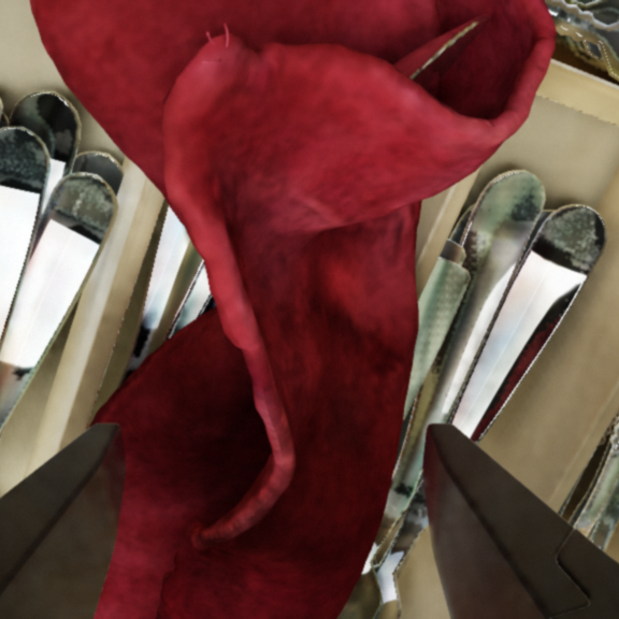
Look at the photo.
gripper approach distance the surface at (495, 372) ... 10.6 centimeters.
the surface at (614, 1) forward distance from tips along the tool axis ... 12.4 centimeters.
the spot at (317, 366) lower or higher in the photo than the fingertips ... Higher.
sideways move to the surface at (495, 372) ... 6.4 centimeters to the right.
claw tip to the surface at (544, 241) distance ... 14.5 centimeters.
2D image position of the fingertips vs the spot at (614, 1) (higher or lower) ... Lower.
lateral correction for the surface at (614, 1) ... Right.
